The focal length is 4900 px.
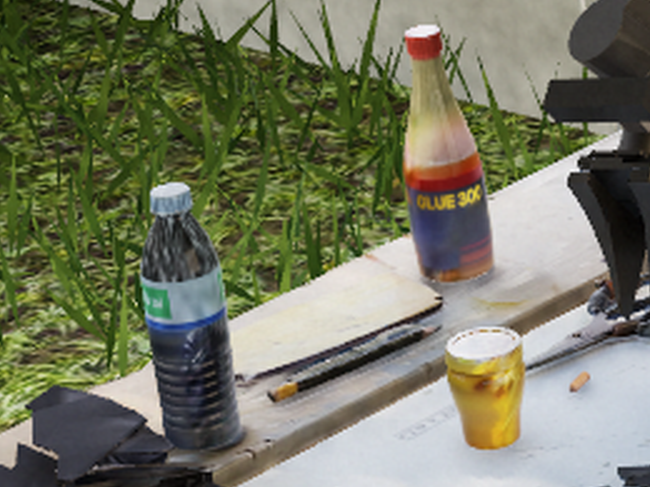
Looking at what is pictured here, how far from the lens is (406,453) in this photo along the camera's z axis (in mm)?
3732

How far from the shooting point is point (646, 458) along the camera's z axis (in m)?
3.674

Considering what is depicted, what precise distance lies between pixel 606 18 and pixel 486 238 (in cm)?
28.1

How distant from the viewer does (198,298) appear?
370.9cm

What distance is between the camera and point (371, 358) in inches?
152.16

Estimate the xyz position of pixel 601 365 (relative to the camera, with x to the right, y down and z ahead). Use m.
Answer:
(0.216, 0.096, 3.832)

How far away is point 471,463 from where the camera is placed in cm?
370.2

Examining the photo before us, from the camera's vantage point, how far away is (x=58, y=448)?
3697mm

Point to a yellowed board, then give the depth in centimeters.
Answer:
[413, 300], 395.7 centimeters

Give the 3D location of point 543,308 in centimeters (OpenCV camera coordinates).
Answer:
(17.5, 5.2, 393.1)

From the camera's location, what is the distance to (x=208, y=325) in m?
3.720

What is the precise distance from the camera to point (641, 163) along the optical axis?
147.71 inches
